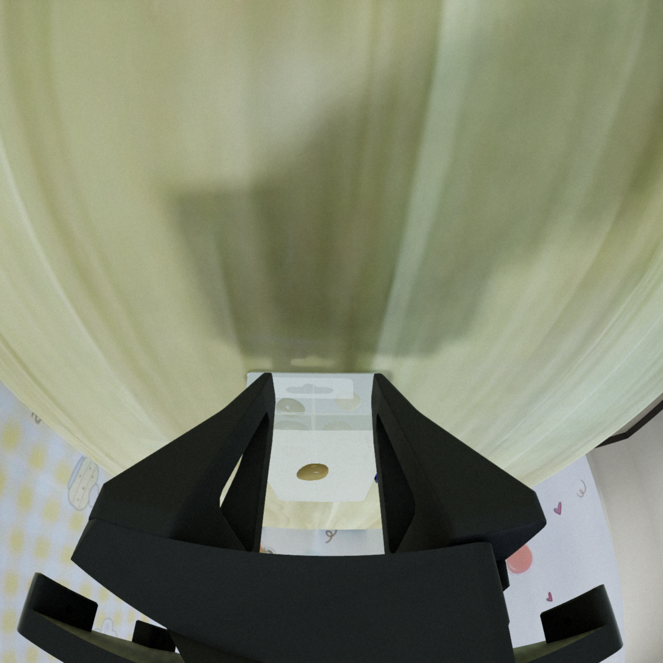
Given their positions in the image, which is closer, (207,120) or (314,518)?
(207,120)

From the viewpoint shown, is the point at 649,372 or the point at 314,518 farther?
the point at 314,518

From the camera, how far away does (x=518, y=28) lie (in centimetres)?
4.5

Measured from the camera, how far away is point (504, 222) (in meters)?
0.09

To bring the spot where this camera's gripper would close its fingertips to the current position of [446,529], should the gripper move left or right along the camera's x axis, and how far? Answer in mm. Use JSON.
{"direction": "right", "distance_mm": 22}

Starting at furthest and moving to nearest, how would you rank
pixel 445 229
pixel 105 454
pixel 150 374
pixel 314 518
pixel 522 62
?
pixel 314 518 → pixel 105 454 → pixel 150 374 → pixel 445 229 → pixel 522 62

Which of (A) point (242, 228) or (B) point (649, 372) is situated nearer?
(A) point (242, 228)

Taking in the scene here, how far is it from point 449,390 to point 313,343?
79 millimetres

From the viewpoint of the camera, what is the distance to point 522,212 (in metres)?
0.09

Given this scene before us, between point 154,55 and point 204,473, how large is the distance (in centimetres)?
9.7

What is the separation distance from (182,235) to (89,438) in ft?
0.88

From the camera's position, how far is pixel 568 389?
6.55 inches

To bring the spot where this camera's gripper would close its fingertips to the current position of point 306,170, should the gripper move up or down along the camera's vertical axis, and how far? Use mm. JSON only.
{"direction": "up", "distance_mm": 63}

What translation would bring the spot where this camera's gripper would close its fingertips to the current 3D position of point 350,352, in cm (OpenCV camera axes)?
(1.1, -1.1, 1.6)

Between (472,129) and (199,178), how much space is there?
7.5cm

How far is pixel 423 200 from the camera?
8.5 cm

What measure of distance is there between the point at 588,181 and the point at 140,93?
133 mm

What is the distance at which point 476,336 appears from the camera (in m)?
0.13

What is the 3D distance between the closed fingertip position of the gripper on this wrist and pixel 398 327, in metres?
0.04

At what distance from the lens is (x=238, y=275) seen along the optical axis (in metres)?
0.10

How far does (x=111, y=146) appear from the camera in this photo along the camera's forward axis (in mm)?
67

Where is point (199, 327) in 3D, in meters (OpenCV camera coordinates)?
(-0.053, -0.002, 0.124)

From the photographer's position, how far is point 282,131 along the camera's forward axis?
0.231ft

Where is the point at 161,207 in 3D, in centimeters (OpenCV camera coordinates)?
(-5.1, -3.7, 8.4)

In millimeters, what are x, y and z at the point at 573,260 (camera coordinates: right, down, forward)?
(91, -27, 96)

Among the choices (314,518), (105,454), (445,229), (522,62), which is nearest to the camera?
(522,62)
